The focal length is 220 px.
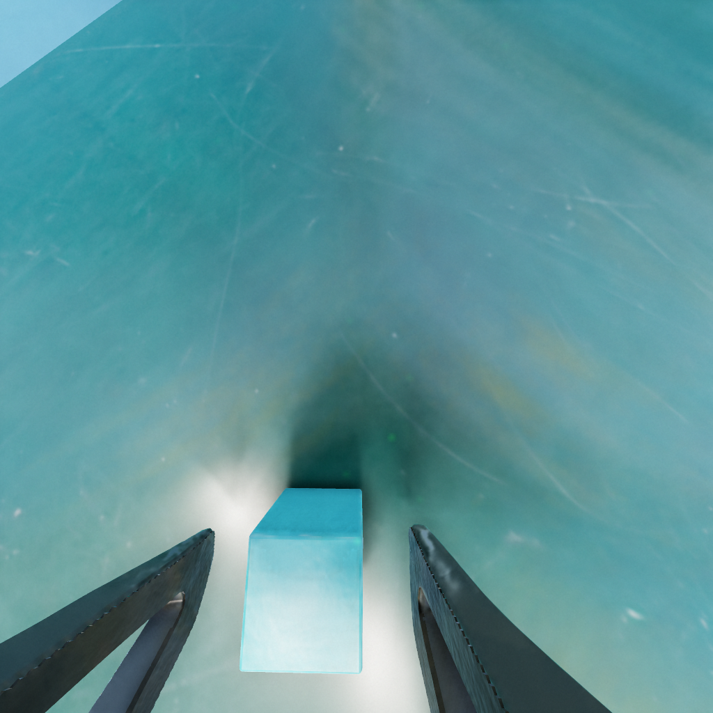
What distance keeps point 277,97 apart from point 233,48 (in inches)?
1.69

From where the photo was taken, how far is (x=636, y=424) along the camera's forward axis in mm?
88

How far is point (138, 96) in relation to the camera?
0.118 meters

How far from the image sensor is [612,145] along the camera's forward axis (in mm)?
109

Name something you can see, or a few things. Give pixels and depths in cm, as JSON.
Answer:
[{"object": "teal block", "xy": [317, 587], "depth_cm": 5.5}]

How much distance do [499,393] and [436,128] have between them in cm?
13.3

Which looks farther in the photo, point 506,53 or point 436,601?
point 506,53

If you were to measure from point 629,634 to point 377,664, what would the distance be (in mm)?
89

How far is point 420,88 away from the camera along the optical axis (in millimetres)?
116

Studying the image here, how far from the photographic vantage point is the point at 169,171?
110 millimetres

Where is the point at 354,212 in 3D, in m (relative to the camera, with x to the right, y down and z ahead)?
(-0.001, -0.068, 0.105)

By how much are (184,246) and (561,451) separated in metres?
0.185

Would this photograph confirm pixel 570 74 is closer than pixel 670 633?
No

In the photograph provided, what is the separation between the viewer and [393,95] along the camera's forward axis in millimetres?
116

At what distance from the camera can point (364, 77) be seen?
11.8cm

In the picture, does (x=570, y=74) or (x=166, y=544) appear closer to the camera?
(x=166, y=544)

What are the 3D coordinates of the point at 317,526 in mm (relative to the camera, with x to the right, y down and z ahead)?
(-11, 47, 61)

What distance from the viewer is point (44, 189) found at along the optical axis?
0.359 ft
